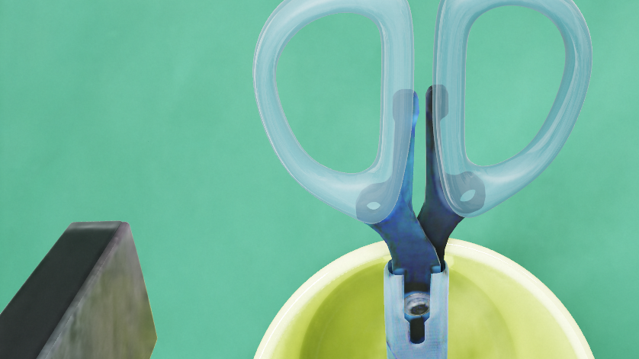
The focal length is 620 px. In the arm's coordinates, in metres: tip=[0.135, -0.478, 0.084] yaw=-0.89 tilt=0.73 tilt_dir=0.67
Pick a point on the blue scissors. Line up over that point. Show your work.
Blue scissors: at (463, 181)
Spot straight below the gripper: (428, 240)
Gap right in the image ≈ 0.007 m
Gap up in the image ≈ 0.011 m
Image right, in the arm's axes = (cos(yaw), sin(yaw)) = (cos(-0.89), sin(-0.89)) = (0.629, -0.777)
Image up, in the arm's axes = (-sin(yaw), cos(yaw)) = (0.777, 0.629)
Move = gap right * image right + gap up * image up = 0.007 * (0.629, -0.777) + 0.011 * (0.777, 0.629) = (0.013, 0.001) m
Target = tip + move = (0.135, -0.478) + (0.013, 0.001) = (0.148, -0.477) m
Distance to move = sqrt(0.013^2 + 0.001^2) = 0.013 m
Already lined up (within 0.02 m)? 0.013 < 0.02, so yes
